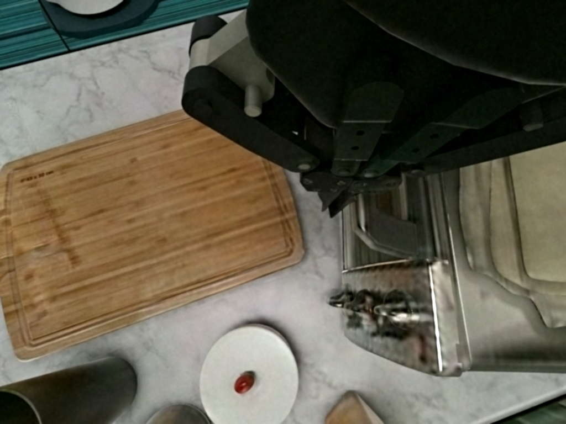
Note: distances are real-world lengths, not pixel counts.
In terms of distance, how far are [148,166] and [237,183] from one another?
142mm

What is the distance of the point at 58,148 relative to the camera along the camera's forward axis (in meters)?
0.439

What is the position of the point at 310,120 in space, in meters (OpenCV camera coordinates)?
(0.011, -0.037, 0.113)

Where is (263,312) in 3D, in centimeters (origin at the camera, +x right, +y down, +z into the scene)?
(-2.7, 14.2, 39.3)

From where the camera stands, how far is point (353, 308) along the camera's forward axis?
265mm

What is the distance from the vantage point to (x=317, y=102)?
0.076 m

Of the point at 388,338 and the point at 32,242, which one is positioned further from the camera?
the point at 32,242

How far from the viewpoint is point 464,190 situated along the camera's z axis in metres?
0.220

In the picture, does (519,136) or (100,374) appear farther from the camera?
(100,374)

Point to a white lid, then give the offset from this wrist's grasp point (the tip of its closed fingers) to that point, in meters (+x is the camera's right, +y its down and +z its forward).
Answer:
(254, 394), offset (-0.064, 0.213, 0.109)

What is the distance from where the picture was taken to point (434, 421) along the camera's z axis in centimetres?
35.7

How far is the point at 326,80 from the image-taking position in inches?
2.67

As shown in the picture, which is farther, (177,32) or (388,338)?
(177,32)

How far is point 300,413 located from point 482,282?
0.288 m

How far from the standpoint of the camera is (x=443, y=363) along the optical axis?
0.190 m

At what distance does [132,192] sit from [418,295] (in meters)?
0.400

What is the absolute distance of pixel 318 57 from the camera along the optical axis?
0.200 feet

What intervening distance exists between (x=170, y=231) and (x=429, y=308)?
1.111 feet
